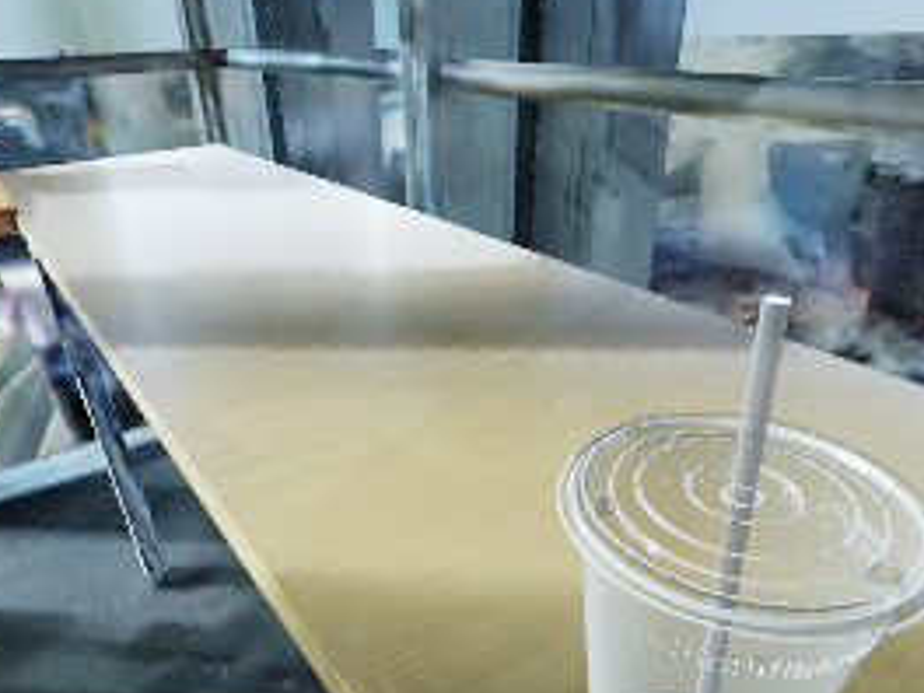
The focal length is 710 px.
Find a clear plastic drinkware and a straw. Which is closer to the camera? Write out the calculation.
Clear plastic drinkware: at (635, 484), depth ≈ 19.9 cm
Straw: at (768, 376), depth ≈ 17.8 cm
Depths: 17.8 < 19.9
Closer to the camera: straw
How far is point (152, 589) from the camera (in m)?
1.426
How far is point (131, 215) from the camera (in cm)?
101.9
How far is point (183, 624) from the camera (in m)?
1.341
